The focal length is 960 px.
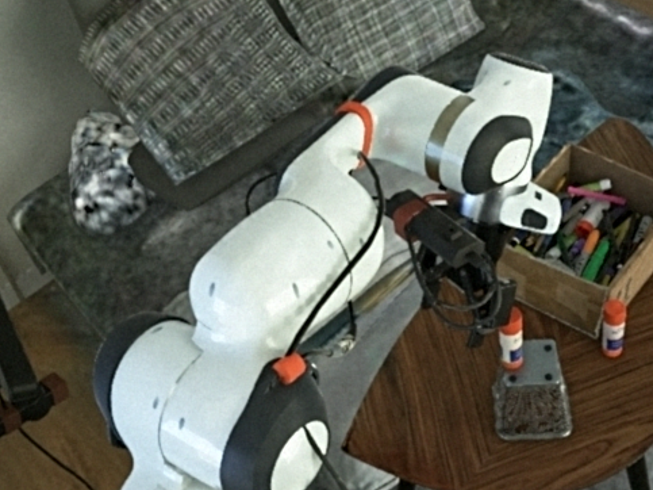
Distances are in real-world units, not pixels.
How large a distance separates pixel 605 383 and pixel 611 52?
1.464m

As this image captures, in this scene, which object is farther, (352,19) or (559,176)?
(352,19)

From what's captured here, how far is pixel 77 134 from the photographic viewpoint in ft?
8.447

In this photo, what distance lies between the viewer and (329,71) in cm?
244.7

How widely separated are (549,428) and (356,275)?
59.1cm

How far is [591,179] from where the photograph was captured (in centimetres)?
149.6

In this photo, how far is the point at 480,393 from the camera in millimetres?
1338

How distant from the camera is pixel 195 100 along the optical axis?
2257 millimetres

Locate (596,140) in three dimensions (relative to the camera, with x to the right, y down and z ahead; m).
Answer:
(0.456, -0.177, 1.621)

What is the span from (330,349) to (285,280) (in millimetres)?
88

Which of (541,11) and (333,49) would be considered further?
(541,11)

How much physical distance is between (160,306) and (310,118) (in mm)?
620

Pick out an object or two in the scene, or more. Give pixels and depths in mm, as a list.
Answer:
- cushion [222,61]: 2294 mm
- mottled cloth [103,192]: 2403 mm
- glue stick [506,349]: 1196 mm

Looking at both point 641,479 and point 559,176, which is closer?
point 641,479

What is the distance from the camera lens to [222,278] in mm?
749

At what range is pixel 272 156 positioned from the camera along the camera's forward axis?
241.8 centimetres

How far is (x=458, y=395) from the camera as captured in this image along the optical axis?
1.341 m

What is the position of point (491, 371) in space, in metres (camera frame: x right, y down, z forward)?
(0.233, 0.179, 1.358)
